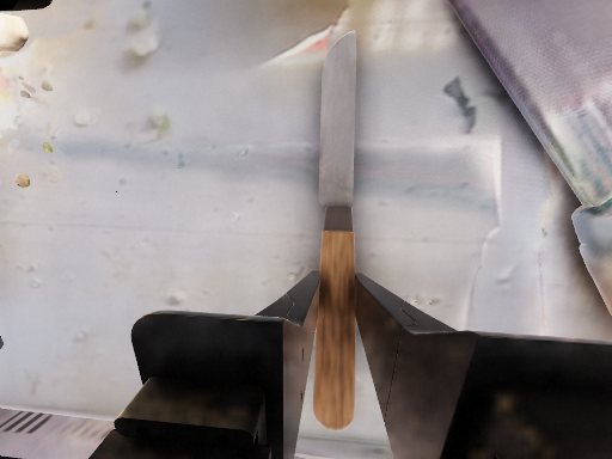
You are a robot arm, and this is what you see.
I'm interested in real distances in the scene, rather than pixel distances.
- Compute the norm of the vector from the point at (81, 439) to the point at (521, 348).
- About 20 inches
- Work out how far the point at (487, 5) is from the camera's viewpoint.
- About 4 inches
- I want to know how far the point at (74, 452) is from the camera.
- About 11 inches
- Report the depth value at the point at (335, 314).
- About 4 inches
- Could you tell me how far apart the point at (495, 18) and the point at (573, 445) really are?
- About 7 inches
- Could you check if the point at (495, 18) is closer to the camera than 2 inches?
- No
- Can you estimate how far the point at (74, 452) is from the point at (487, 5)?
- About 24 inches
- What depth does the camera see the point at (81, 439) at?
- About 11 inches
